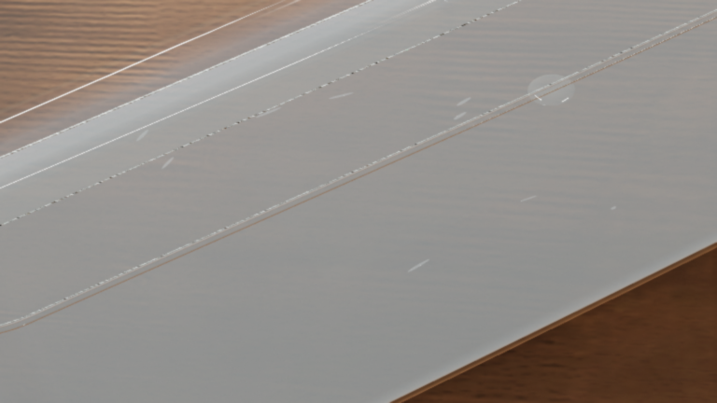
Question: Guess how far the spot at pixel [586, 333] is from the lens. Round it. Don't use digits.
Answer: seventeen inches

Question: For this image, determine the depth of the spot at pixel [675, 353]. Round it. Don't use digits.
Answer: sixteen inches

Question: What depth does the camera see the spot at pixel [498, 384] at? Round it. Don't use digits.
Answer: sixteen inches

Question: Give me the depth of the spot at pixel [698, 322]. Round it. Don't use digits.
Answer: seventeen inches

Question: Work out how far the spot at pixel [705, 344] is from the camera's viewpoint. Round it. Don't use digits.
Answer: sixteen inches

